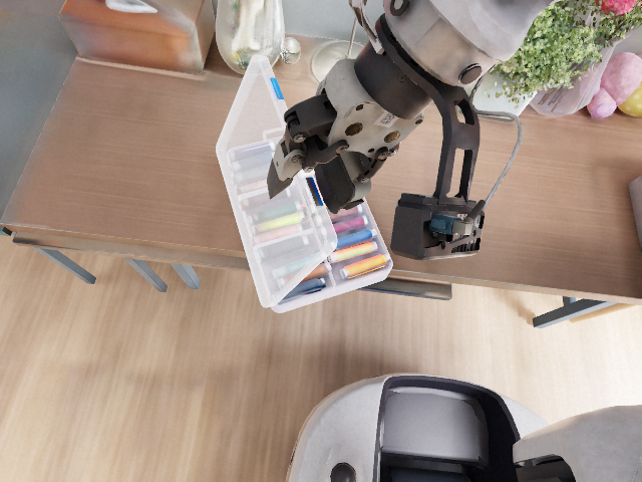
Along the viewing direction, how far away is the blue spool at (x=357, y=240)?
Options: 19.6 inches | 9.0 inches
19.6 inches
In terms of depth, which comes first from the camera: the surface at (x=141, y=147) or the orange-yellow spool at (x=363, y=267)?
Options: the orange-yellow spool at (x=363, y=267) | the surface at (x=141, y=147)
the orange-yellow spool at (x=363, y=267)
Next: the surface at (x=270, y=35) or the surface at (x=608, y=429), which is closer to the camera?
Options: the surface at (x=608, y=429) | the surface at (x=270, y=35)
the surface at (x=608, y=429)
